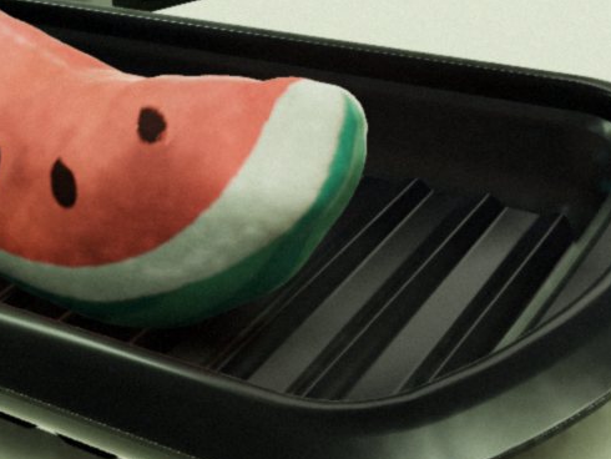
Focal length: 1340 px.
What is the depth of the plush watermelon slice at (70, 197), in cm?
26.2
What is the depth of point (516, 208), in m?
0.296
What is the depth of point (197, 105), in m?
0.232
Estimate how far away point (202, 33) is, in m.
0.337
